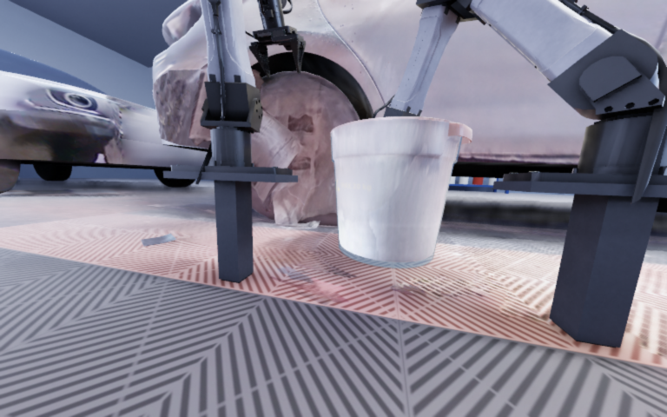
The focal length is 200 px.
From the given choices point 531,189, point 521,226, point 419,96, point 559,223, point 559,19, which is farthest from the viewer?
point 559,223

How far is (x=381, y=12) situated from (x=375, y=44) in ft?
0.313

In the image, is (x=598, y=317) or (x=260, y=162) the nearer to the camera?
(x=598, y=317)

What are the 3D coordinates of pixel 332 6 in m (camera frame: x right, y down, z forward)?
(-0.005, -0.705, 0.711)

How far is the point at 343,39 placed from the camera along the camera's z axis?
69.6 cm

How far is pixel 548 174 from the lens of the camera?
0.223 meters

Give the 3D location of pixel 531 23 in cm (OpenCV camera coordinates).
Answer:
(26.7, -24.8, 27.4)

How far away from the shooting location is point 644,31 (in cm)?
53.4

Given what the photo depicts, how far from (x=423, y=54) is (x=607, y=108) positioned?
30.2 centimetres

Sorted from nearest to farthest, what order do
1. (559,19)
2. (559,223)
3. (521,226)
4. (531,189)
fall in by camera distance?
(531,189) → (559,19) → (521,226) → (559,223)

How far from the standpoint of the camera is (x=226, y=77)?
321 mm

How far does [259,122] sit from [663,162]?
50.1cm

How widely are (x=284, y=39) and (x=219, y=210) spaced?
1.541 feet

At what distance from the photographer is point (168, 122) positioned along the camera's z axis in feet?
3.374

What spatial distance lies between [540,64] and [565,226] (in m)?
1.128

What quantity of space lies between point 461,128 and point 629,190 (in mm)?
226

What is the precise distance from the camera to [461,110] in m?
0.666

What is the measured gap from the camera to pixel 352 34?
2.266 ft

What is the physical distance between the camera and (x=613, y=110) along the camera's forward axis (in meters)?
0.213

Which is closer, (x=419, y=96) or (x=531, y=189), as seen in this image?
(x=531, y=189)

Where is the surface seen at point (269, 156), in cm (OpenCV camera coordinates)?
(-24.4, -19.8, 77.8)

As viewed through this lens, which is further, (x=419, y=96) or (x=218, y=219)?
(x=419, y=96)

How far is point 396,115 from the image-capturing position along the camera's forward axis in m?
0.462
